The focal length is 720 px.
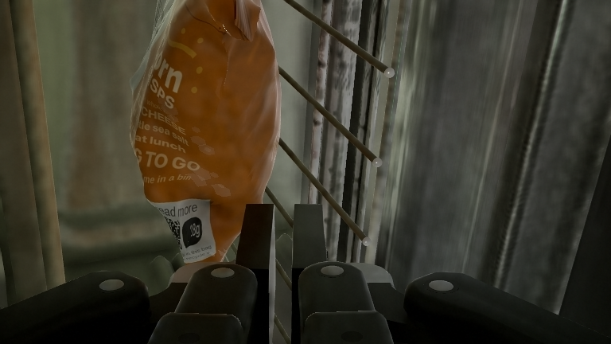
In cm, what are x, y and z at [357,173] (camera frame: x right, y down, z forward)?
(2.2, 0.1, 31.0)

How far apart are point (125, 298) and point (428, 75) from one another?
18.4 centimetres

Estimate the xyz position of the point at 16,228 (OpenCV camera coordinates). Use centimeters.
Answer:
(-10.2, 2.0, 25.5)

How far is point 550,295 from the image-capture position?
21.9 cm

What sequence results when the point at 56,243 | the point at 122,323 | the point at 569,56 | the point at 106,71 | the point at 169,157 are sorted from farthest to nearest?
the point at 106,71 > the point at 56,243 > the point at 169,157 > the point at 569,56 > the point at 122,323

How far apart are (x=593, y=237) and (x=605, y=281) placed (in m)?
0.01

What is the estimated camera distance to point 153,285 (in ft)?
1.22

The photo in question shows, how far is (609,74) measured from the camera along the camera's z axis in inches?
7.31

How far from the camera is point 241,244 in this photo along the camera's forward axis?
0.15m

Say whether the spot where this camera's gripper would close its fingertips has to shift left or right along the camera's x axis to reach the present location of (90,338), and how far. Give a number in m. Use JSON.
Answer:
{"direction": "left", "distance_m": 0.031}

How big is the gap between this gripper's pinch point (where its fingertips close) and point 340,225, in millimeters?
161

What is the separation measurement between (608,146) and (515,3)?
0.197 ft

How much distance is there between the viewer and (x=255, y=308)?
13.5cm

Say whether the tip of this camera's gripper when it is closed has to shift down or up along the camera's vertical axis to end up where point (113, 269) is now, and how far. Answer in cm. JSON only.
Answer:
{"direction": "down", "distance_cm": 3.3}

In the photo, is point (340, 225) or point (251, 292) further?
point (340, 225)

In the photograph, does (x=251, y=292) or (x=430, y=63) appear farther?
(x=430, y=63)

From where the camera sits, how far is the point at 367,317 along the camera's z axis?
4.08 inches

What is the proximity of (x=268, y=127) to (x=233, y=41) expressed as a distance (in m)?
0.04

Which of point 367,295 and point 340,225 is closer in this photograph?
point 367,295

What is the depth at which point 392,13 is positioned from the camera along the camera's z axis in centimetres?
29.5

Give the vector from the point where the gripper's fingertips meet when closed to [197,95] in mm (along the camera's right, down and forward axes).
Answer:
(-23, -38, 15)

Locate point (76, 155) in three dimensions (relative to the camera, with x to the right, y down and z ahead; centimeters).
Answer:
(-11.8, -0.8, 37.4)

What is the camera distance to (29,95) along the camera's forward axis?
0.781 ft

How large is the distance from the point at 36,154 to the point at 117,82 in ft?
0.44

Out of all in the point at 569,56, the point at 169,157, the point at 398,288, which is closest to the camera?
the point at 569,56

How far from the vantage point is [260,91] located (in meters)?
0.20
